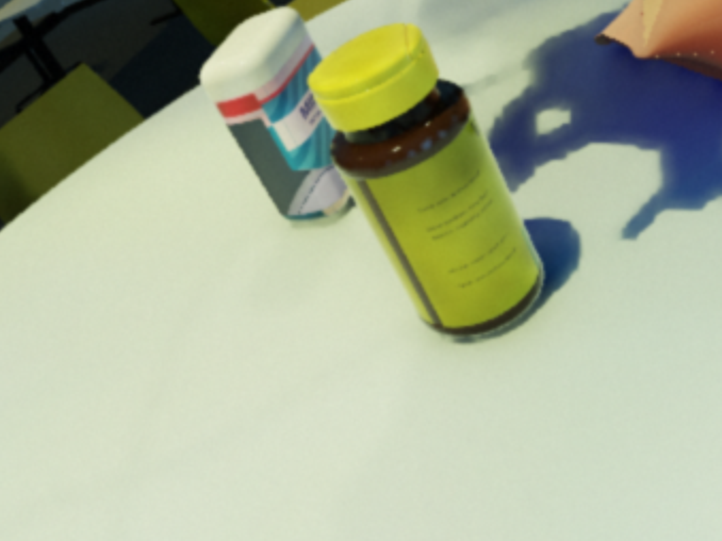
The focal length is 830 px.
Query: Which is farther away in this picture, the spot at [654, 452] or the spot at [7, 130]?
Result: The spot at [7, 130]
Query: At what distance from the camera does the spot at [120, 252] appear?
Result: 497 millimeters
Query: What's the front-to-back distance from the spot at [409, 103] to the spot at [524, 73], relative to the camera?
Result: 187 millimeters
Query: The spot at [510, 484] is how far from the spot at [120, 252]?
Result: 315 millimeters
